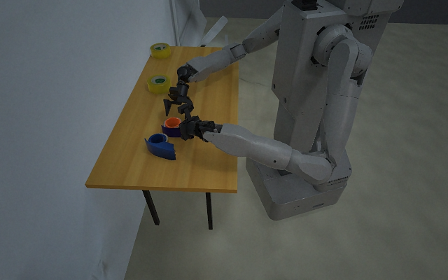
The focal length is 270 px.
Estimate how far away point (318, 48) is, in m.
1.014
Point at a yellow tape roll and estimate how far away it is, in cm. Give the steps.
Position in the image: (157, 82)
Endpoints: (147, 85), (170, 82)
Apparent size = √((170 - 147)² + (85 - 82)²) = 23 px
Physical size ≈ 12.6 cm
Distance from the camera = focal length · physical size / apparent size = 270 · 12.6 / 23 = 147.9 cm
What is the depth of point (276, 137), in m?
1.562
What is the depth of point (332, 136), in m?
0.962
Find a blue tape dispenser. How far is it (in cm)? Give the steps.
Position in the image: (159, 140)
Endpoints: (156, 133), (164, 158)
Apparent size = √((164 - 156)² + (158 - 133)²) = 26 px
Physical size ≈ 12.0 cm
Distance from the camera = focal length · physical size / apparent size = 270 · 12.0 / 26 = 124.6 cm
